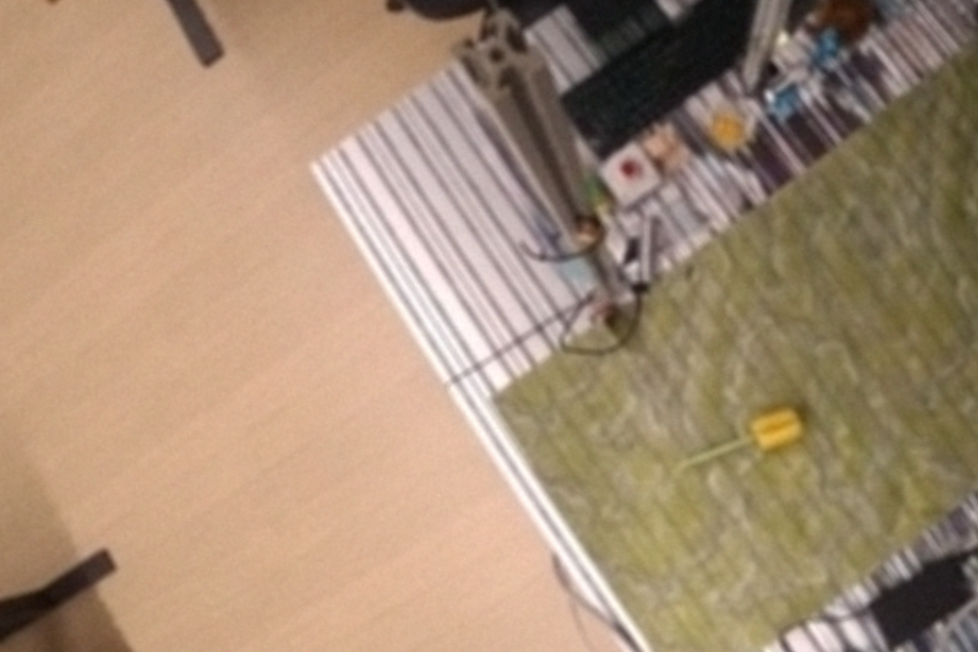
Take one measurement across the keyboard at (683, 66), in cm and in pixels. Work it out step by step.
Physical size ≈ 13.1 cm
Edge pixels: (657, 28), (700, 90)
Size in the image = √((700 − 657)² + (90 − 28)²) = 75 px
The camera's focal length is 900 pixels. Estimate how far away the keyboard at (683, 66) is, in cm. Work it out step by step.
Depth = focal length × physical size / size in the image = 900 × 13.1 / 75 = 157.2 cm
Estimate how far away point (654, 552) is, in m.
1.367
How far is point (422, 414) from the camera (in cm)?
223.0
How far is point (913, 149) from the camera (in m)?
1.410
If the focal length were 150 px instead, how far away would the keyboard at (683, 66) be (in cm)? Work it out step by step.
Depth = focal length × physical size / size in the image = 150 × 13.1 / 75 = 26.2 cm
